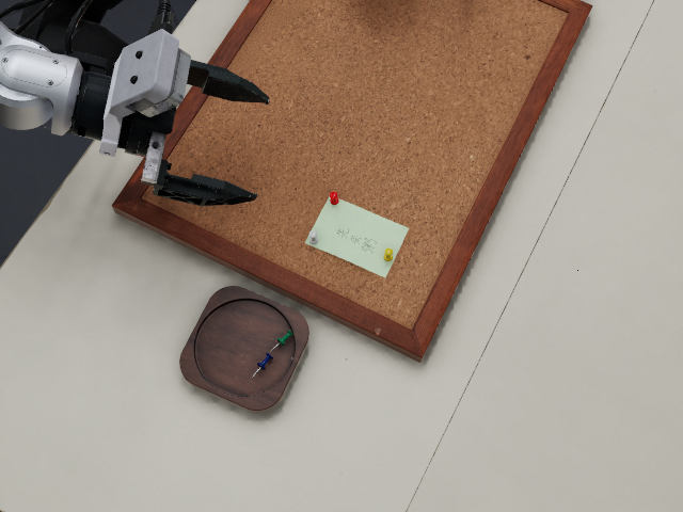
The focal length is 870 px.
The spot at (x=371, y=250) and the green note seen at (x=344, y=220) sit about 3.7 centimeters from each other.
The distance between the lens and the spot at (x=603, y=430) is 70.8 centimeters.
The brown tray seen at (x=232, y=357) lies at a distance from the spot at (x=639, y=393) of about 33.9 centimeters.
Along the camera's viewing axis, the green note seen at (x=344, y=220) is 75.5 centimeters out.
A string stretched from the spot at (x=603, y=430) to the spot at (x=598, y=272) would measure 13.8 centimeters.
